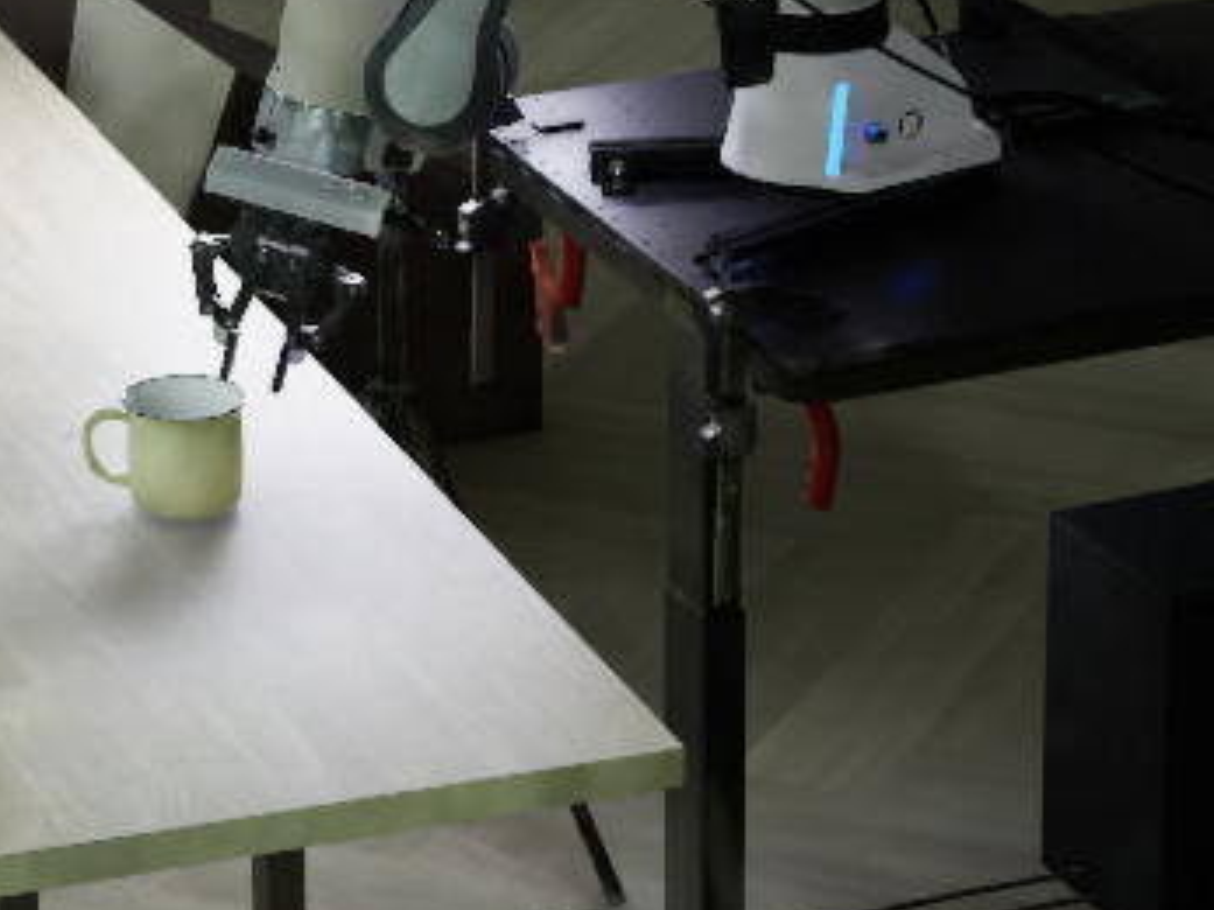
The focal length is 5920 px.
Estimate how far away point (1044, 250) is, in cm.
467.0
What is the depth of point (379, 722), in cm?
412.3
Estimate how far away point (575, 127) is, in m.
4.963
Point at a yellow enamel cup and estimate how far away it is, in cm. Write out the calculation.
Pixel: (194, 474)
Opposite edges: (84, 448), (244, 448)
Size in pixels = 244 − 84 = 160 px
True size ≈ 12.4 cm
Depth = focal length × true size / size in pixels = 5920 × 12.4 / 160 = 458.8 cm
